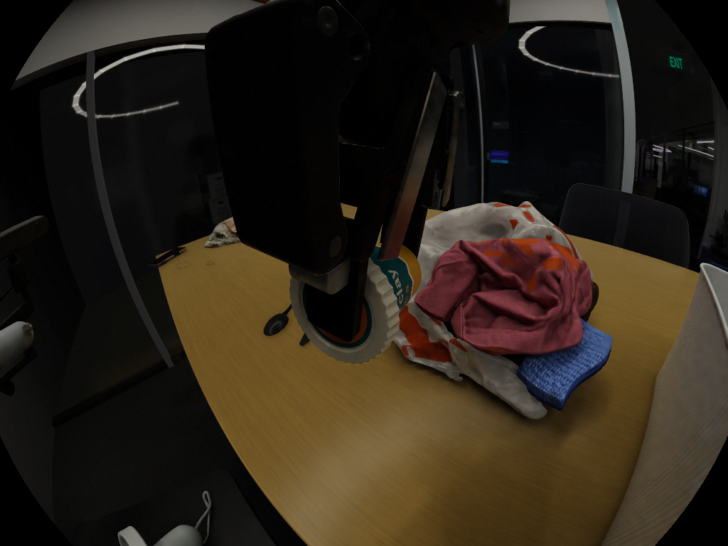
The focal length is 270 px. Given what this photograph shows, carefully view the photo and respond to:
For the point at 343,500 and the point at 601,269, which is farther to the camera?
the point at 601,269

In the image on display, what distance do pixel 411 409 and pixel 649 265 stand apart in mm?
734

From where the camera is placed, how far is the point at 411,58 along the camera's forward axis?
0.210 feet

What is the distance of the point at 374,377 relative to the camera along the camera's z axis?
303 millimetres

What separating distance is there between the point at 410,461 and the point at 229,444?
1.419 meters

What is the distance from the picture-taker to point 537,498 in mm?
139

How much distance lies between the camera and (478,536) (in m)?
0.126

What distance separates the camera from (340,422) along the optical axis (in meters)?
0.249

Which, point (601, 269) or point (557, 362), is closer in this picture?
point (557, 362)

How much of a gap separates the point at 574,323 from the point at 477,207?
243 millimetres

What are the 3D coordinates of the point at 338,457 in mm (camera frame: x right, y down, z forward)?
(-24, 169, 212)

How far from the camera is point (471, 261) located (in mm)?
312

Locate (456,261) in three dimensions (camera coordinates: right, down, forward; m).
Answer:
(0.105, -0.013, 0.298)

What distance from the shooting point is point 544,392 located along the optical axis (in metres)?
0.197

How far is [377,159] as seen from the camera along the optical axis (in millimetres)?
71

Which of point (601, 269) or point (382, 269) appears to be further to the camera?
point (601, 269)

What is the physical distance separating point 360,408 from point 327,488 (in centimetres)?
9.6
